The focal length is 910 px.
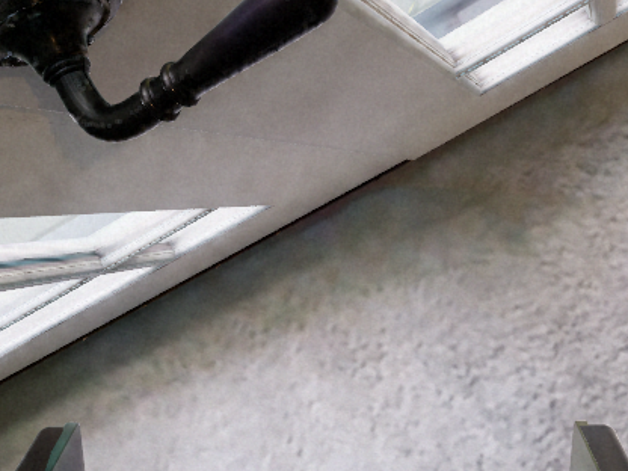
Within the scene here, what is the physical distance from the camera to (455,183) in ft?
3.85

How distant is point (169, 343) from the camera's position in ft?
4.33

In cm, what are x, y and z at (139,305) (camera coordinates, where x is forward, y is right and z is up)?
(131.8, -25.0, -10.1)

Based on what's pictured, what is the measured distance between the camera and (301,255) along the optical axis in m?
1.25

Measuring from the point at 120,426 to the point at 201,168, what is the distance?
75.8 centimetres

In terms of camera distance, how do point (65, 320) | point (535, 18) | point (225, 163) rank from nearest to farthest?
point (225, 163) → point (535, 18) → point (65, 320)

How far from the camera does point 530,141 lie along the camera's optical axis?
44.94 inches

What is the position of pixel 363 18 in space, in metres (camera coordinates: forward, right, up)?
(0.521, 0.028, 0.124)

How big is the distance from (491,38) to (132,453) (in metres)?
0.86

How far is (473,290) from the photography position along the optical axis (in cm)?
117.4

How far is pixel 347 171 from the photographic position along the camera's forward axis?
1045 millimetres

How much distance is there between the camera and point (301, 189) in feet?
3.32

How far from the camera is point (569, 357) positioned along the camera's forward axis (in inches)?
44.85

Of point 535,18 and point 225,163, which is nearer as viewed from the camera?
point 225,163

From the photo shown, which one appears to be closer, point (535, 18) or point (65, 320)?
point (535, 18)

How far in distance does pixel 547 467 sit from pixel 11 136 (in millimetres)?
901

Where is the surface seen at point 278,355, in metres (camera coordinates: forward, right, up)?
(1.267, -0.049, -0.167)

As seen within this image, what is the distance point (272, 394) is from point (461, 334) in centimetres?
28.2

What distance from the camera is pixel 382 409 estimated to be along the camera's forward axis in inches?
48.11

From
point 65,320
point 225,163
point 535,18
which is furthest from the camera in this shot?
point 65,320

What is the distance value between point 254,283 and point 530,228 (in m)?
0.39

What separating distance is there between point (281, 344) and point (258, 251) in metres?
0.13
